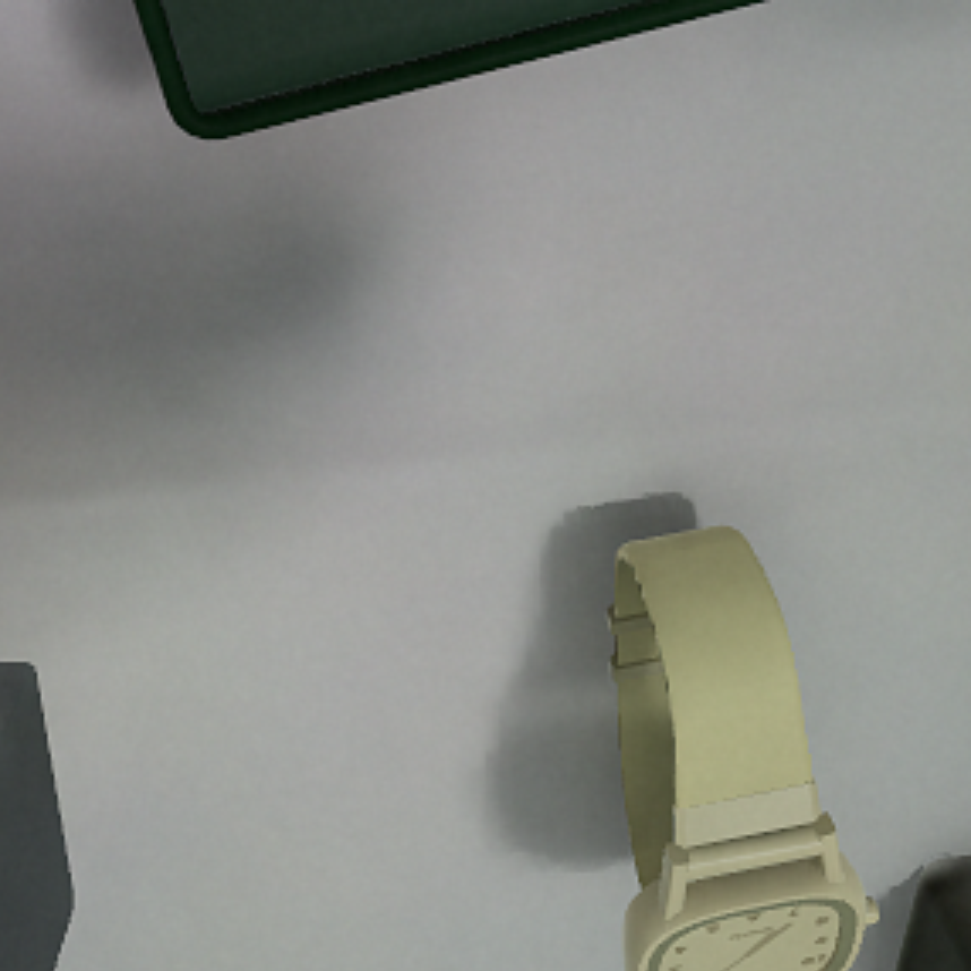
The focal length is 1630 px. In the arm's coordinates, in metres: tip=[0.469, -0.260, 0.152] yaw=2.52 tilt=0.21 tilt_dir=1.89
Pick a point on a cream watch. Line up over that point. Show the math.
Cream watch: at (724, 758)
Where the gripper would land: (356, 39)
Offset right in the image ≈ 0.040 m
Offset up in the image ≈ -0.081 m
Image right, in the arm's axes = (cos(yaw), sin(yaw)) = (cos(2.52), sin(2.52)) = (-0.813, 0.582)
Image up, in the arm's axes = (-sin(yaw), cos(yaw)) = (-0.582, -0.813)
Move = offset right × image right + offset up × image up = 0.040 × (-0.813, 0.582) + (-0.081) × (-0.582, -0.813) = (0.015, 0.089) m
Goal = tip + move = (0.469, -0.260) + (0.015, 0.089) = (0.484, -0.171) m
Length of the move = √(0.015² + 0.089²) = 0.090 m
Lined up to begin with (within 0.02 m)? 0.090 ≥ 0.02, so no
